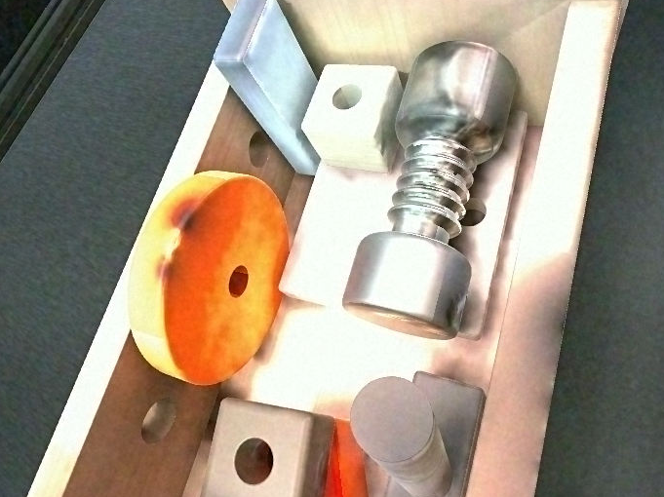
How far off is the off-white cube nut at (x=362, y=138) from whoever took this picture in centimetres? Roughly is fine. Leave out the unit.
Answer: 16
How far off is the orange wheel at (x=237, y=224) from whoever took this picture in centimetres? Roughly is fine. Leave out the unit.
Answer: 15
How far off is the blue-grey block at (x=252, y=68) from whoever took this picture in centimetres? Roughly is fine. Leave out the unit.
Answer: 15
